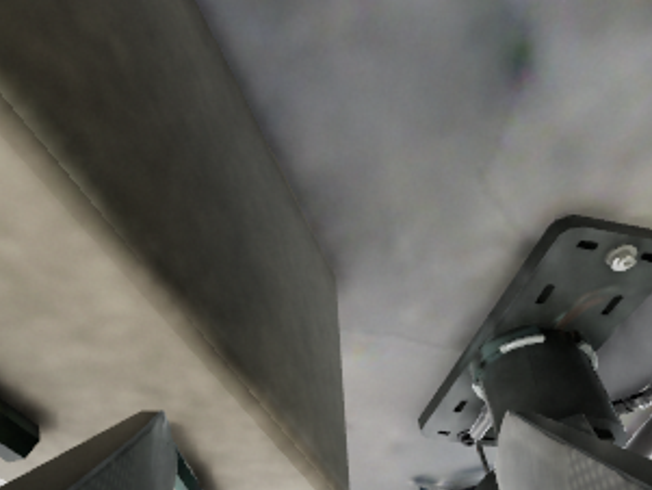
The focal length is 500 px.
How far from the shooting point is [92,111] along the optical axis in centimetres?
10.3

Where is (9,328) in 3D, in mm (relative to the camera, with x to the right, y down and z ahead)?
(-76, 21, 115)

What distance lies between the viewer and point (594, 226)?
251mm

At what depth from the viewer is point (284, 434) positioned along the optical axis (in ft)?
0.495

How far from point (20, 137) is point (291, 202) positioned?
0.157 m

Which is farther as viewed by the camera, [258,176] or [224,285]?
[258,176]

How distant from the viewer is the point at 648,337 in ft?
1.032

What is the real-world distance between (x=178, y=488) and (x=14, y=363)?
6.6cm

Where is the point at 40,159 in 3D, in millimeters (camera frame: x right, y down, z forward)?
(-52, -15, 89)

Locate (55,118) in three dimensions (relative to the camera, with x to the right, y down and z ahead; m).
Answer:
(-0.050, -0.023, 0.091)

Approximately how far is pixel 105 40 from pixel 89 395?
9.2 cm

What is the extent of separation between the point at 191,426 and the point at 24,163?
0.089 m

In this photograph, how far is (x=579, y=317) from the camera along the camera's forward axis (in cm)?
28.8

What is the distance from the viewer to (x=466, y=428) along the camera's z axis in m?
0.360

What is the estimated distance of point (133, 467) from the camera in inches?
2.45

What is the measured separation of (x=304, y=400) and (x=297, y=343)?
0.021 meters

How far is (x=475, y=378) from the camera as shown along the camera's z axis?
0.308m

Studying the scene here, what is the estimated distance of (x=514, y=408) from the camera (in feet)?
0.875

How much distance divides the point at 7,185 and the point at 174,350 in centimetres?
5.3
